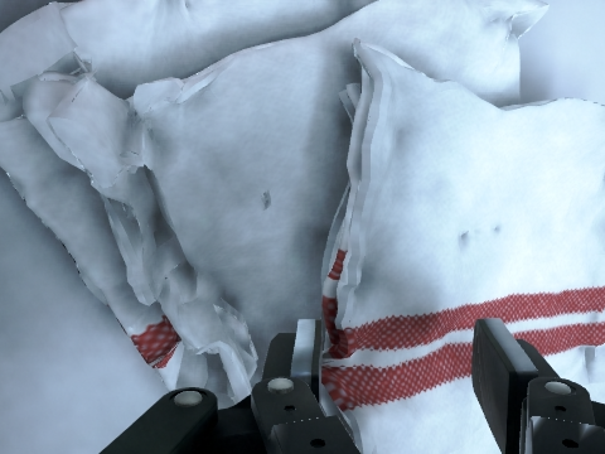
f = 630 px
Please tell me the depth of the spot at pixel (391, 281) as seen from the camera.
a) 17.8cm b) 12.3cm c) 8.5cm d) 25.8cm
a) 17.8cm
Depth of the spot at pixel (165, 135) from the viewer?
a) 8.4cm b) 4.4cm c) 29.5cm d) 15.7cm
d) 15.7cm
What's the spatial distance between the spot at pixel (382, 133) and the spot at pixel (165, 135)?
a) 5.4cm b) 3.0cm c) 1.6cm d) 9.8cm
a) 5.4cm
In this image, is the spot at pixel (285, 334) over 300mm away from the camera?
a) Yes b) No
b) No
